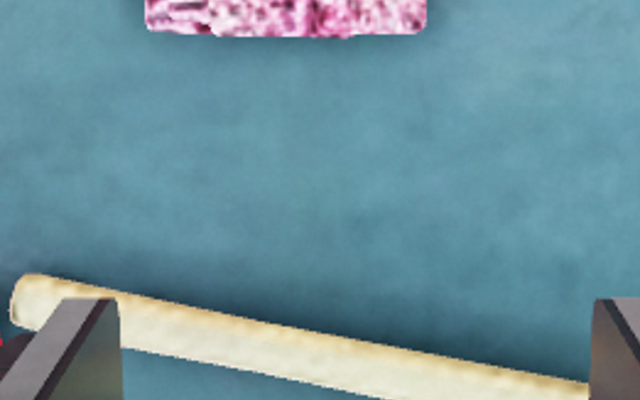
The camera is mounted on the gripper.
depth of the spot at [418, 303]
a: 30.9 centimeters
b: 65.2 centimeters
a

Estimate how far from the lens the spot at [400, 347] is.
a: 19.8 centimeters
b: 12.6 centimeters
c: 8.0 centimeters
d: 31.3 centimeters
d

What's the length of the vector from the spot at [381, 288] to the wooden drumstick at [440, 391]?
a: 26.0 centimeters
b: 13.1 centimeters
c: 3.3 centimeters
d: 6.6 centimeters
c

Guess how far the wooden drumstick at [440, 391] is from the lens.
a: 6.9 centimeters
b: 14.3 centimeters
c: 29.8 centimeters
c

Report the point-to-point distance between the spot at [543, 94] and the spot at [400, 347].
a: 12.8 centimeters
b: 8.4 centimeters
b

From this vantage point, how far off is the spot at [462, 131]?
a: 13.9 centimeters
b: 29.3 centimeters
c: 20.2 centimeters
b

